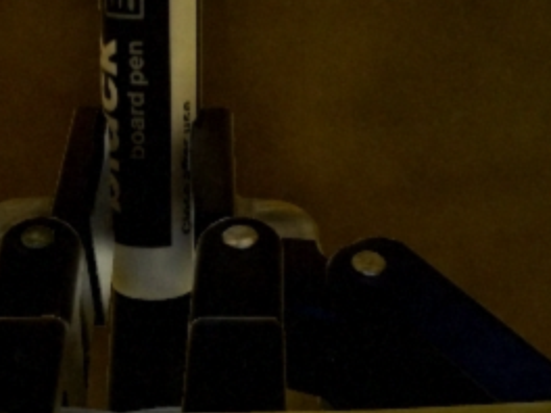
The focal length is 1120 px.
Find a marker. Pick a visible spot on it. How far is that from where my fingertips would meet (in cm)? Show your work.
Where the fingertips would meet: pixel (155, 149), depth ≈ 20.5 cm
Marker: pixel (145, 155), depth ≈ 19.1 cm
Forward = object depth - fingertip depth = 19.1 - 20.5 = -1.4 cm
Right of the fingertips ≈ -0.1 cm
Down from the fingertips ≈ 0.0 cm
Total distance = sqrt(forward^2 + right^2 + down^2) = sqrt((-1.4)^2 + (-0.1)^2 + 0.0^2) = 1.4 cm
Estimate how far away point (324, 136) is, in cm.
22.6
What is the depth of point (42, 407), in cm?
12.6
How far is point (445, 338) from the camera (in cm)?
14.1
